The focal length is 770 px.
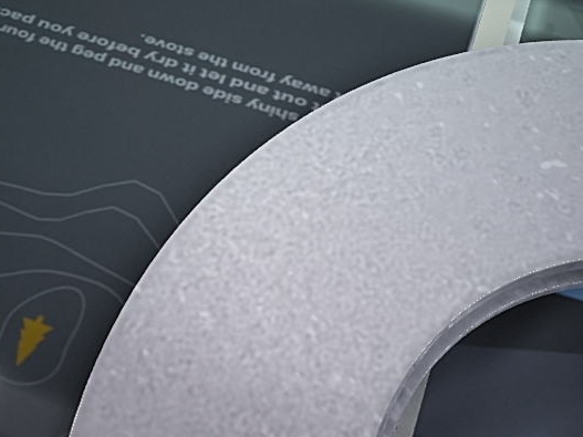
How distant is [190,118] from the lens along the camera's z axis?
0.170m

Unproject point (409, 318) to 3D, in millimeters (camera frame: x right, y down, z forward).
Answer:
(20, 17, 135)

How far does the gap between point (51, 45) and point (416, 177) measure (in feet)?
0.298

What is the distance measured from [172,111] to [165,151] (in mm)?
10

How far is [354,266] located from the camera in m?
0.139

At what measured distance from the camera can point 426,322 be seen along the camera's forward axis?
135 mm

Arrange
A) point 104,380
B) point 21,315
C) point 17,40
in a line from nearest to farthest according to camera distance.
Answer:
point 104,380 → point 21,315 → point 17,40

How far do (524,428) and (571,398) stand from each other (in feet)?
0.036

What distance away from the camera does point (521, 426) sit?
145 millimetres

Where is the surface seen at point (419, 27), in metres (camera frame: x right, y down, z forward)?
(0.030, -0.045, 0.184)

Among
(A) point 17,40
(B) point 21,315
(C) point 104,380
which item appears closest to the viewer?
(C) point 104,380

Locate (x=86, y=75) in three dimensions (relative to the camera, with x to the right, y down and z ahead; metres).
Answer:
(-0.047, -0.032, 0.174)

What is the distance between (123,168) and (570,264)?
0.299ft

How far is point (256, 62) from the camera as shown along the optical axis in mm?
178

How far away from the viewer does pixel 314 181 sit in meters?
0.146

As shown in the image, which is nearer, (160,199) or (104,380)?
(104,380)

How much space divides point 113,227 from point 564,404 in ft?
0.311

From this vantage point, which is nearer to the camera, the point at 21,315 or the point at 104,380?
the point at 104,380

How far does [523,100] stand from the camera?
15.5 cm

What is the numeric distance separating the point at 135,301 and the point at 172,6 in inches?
3.22

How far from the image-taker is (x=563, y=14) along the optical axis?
0.187m

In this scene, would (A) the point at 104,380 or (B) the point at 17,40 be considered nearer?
(A) the point at 104,380

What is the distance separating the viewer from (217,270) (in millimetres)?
137
